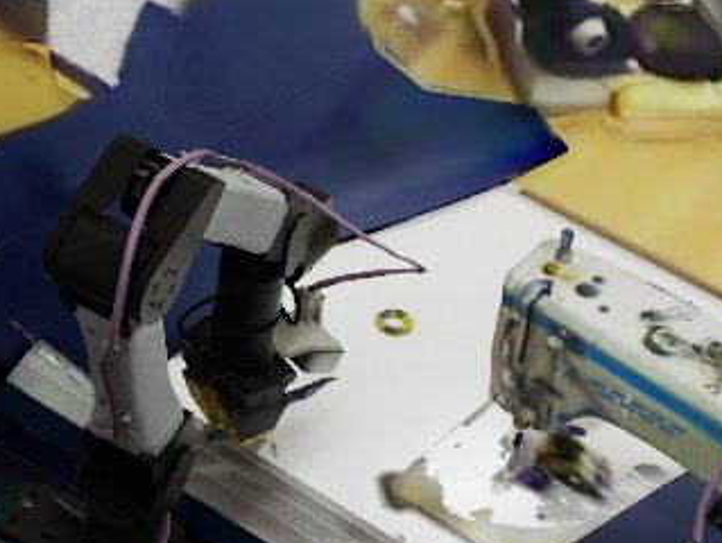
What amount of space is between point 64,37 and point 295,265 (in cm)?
68.5

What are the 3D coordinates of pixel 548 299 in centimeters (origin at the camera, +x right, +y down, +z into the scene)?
(15.7, 2.4, 275.8)

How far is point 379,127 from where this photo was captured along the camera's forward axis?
3.297 m

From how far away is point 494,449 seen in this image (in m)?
2.957

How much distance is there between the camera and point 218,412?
2893mm

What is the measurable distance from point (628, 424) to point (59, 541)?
0.486 meters

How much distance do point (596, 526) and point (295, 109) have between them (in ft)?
2.033

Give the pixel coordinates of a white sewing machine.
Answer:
(551, 376)

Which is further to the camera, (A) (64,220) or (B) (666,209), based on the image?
(B) (666,209)

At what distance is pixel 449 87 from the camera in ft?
11.088

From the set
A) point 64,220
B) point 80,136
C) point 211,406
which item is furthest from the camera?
point 80,136

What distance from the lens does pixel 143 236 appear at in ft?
8.156

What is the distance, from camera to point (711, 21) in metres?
3.468

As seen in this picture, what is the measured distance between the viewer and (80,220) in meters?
2.498

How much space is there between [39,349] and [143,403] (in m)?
0.368

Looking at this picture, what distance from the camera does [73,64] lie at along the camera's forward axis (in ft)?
10.867

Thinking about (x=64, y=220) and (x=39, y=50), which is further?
(x=39, y=50)

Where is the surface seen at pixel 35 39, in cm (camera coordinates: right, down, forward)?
(-32.8, -23.3, 333.6)
